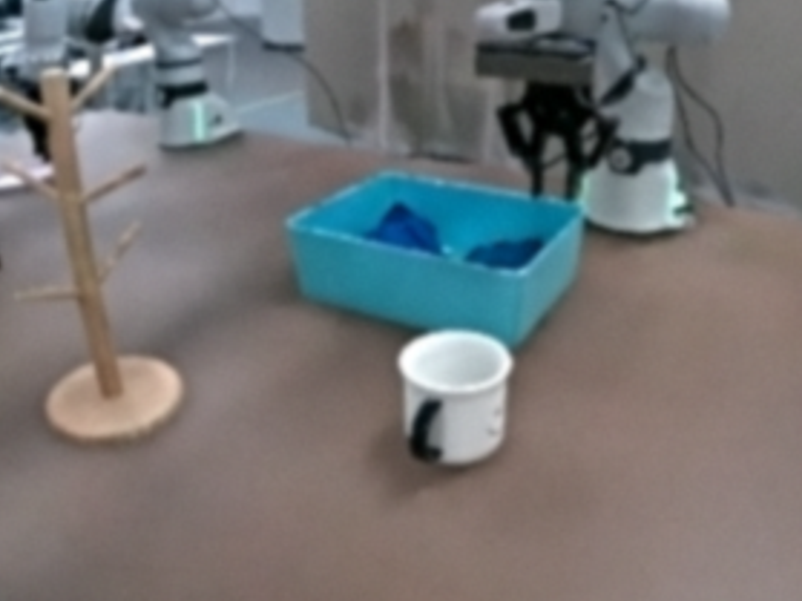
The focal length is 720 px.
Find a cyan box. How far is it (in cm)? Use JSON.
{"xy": [501, 303], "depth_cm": 76.6}
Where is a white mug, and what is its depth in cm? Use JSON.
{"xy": [455, 401], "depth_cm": 57.5}
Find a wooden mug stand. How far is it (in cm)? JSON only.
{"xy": [87, 401], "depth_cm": 65.0}
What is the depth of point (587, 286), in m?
0.938
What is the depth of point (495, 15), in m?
0.676
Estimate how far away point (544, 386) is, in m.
0.721
